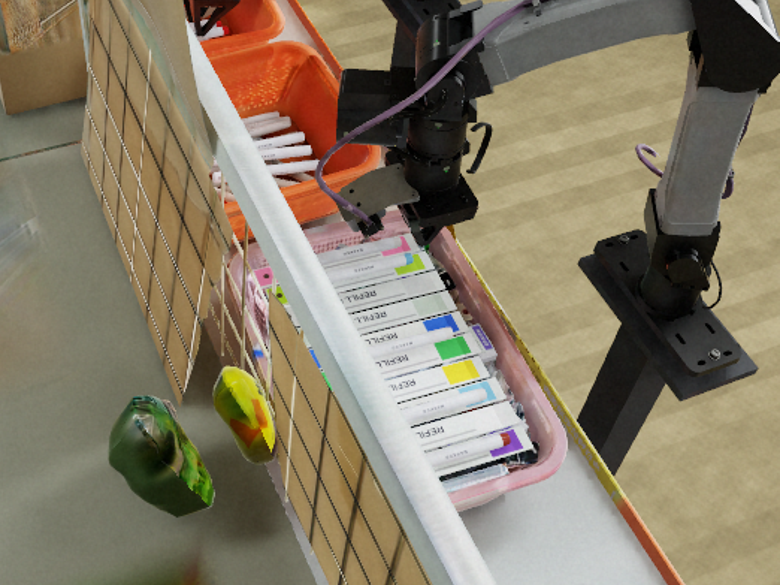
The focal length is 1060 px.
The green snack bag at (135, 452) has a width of 7 cm.
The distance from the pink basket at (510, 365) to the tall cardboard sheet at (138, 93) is 46 cm.
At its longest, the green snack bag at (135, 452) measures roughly 12 cm.
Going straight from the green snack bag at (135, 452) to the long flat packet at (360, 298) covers 30 cm.
